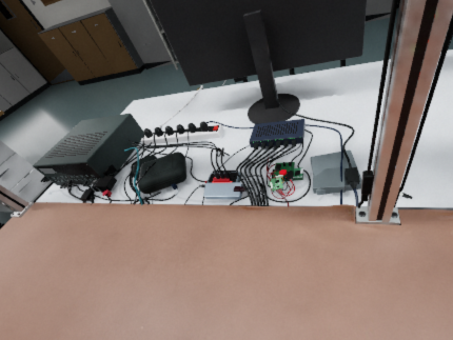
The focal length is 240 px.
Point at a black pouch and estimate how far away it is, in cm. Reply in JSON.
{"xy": [175, 170], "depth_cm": 70.9}
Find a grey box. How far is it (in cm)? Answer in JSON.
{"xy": [330, 181], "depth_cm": 56.9}
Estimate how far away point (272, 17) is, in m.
0.671
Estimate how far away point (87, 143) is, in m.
0.848
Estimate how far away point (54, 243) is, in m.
0.702
